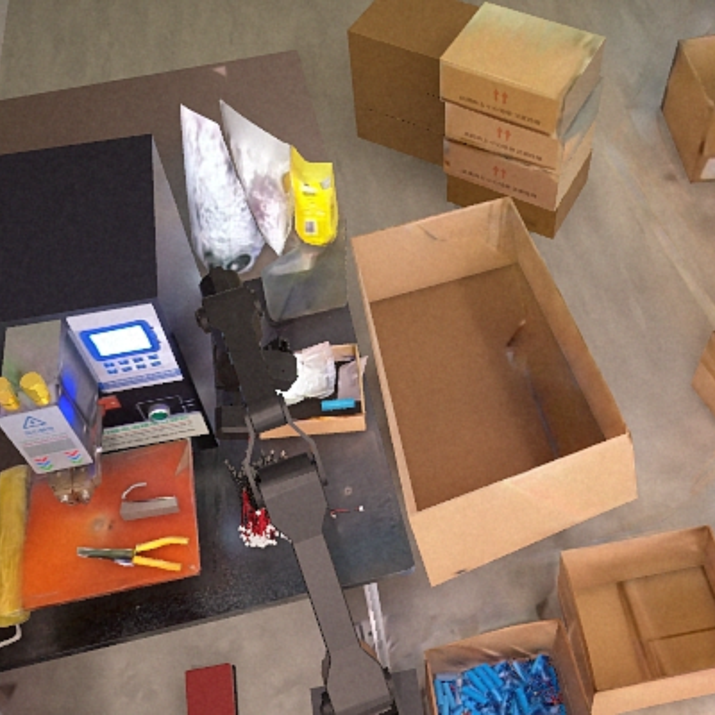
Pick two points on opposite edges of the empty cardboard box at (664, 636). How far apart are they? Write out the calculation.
Real size ~ 33.0 cm
Edge pixels: (643, 536), (678, 700)
Apparent size = sqrt((678 - 643)**2 + (700 - 536)**2) = 168 px
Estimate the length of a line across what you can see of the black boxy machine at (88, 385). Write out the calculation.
Real size ~ 59.1 cm
Edge pixels: (57, 146), (116, 591)
Apparent size = sqrt((116 - 57)**2 + (591 - 146)**2) = 449 px
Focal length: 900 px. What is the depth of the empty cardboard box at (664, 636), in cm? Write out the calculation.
Distance from the camera = focal length * real size / apparent size = 900 * 33.0 / 168 = 176.8 cm
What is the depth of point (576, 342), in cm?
189.3
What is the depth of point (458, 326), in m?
2.135
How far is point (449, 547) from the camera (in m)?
1.715
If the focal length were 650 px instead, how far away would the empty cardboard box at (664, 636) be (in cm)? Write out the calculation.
Distance from the camera = focal length * real size / apparent size = 650 * 33.0 / 168 = 127.7 cm
